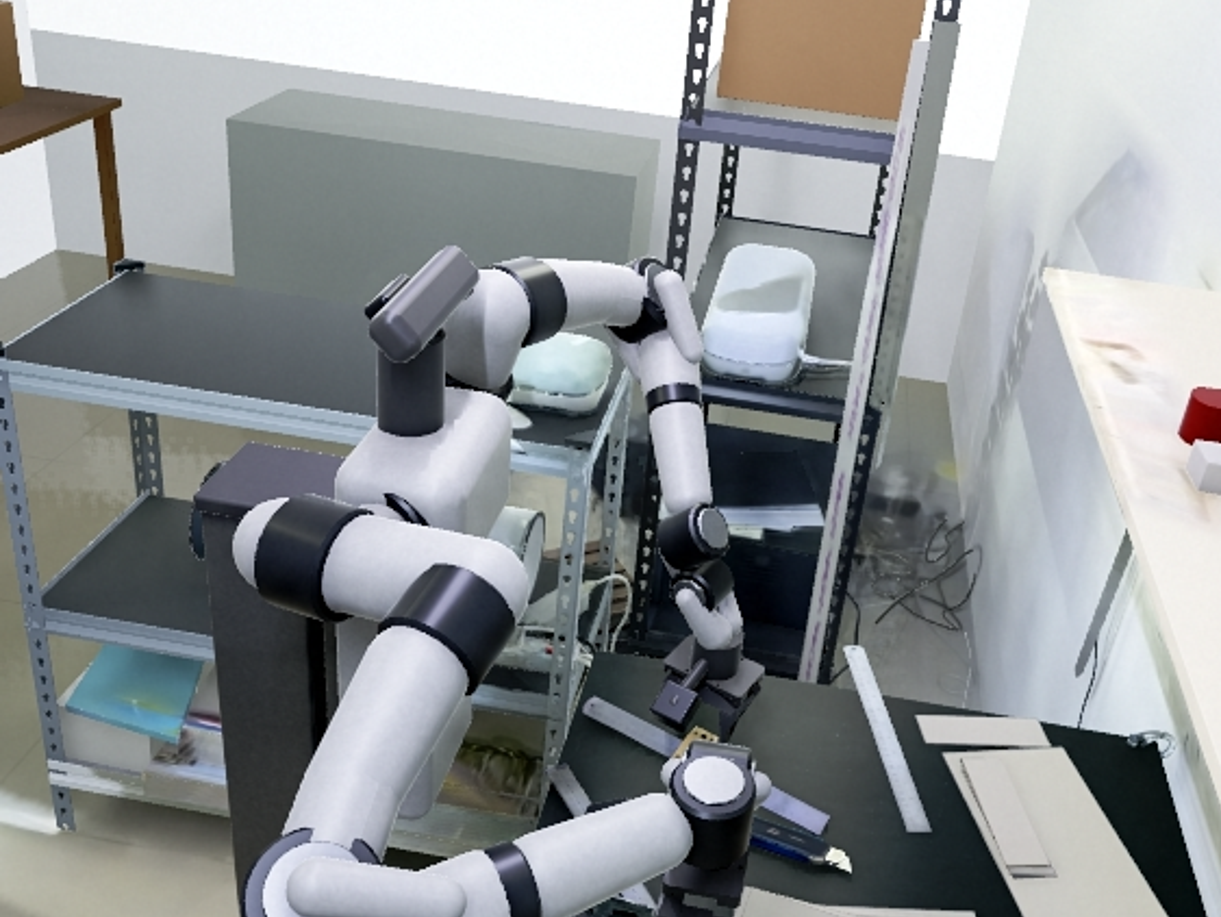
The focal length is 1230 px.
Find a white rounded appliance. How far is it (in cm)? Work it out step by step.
Position in the image: (765, 316)
Endpoints: (708, 306), (807, 320)
Span in the image = √((807 - 708)² + (320 - 306)²) = 100 px
Actual span ≈ 18.2 cm
Distance = focal length · actual span / span in the image = 1230 · 18.2 / 100 = 223.9 cm
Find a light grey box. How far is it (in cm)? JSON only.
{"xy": [1209, 476], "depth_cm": 110.0}
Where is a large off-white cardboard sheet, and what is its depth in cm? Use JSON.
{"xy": [1076, 846], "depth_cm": 138.1}
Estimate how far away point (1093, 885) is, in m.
1.33
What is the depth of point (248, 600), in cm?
116.4
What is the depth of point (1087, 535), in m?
2.18
